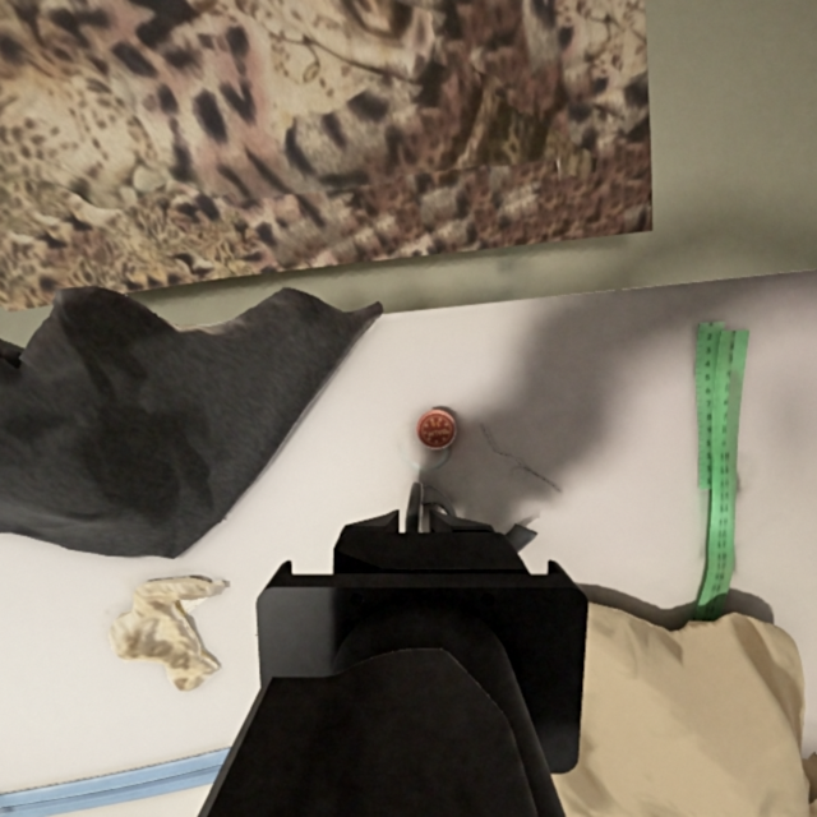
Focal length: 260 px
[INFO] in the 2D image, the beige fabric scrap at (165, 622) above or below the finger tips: below
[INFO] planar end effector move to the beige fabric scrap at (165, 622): left 0.21 m, down 0.10 m
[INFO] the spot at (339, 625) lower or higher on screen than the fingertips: lower
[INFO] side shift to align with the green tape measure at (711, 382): right 0.22 m
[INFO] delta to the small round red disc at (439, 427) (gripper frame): right 0.02 m, up 0.06 m, forward 0.01 m
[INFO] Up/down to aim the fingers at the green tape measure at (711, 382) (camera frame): up
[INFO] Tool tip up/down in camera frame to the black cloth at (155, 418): up
